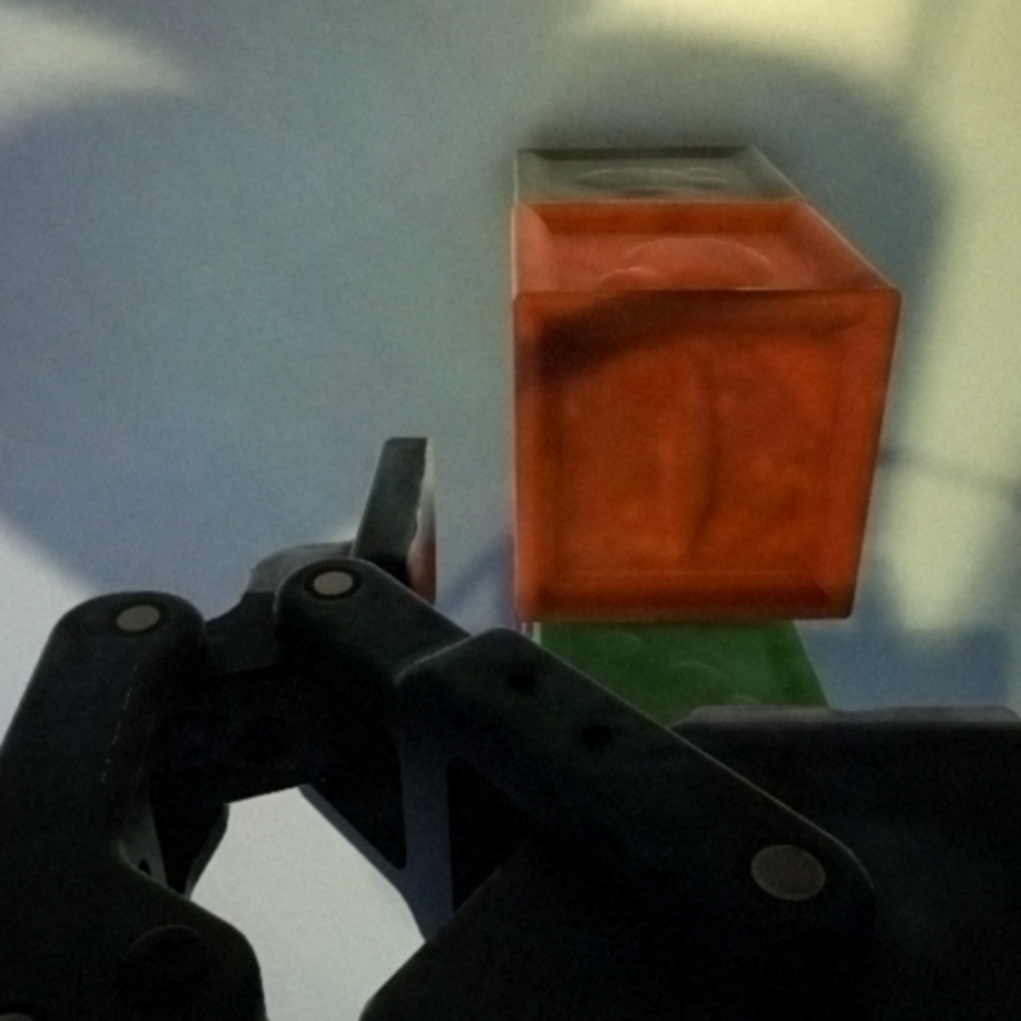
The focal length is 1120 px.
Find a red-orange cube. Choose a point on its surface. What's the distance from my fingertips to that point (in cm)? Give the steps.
Where the fingertips would meet: pixel (720, 457), depth ≈ 17.3 cm
Red-orange cube: pixel (746, 414), depth ≈ 16.4 cm
Ahead = object depth - fingertip depth = 16.4 - 17.3 = -0.9 cm
Right of the fingertips ≈ 0.2 cm
Down from the fingertips ≈ -0.6 cm
Straight-line distance = sqrt(ahead^2 + right^2 + down^2) = sqrt((-0.9)^2 + 0.2^2 + (-0.6)^2) = 1.1 cm
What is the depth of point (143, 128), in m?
0.25
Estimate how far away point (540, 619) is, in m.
0.18
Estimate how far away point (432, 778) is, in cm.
9.8
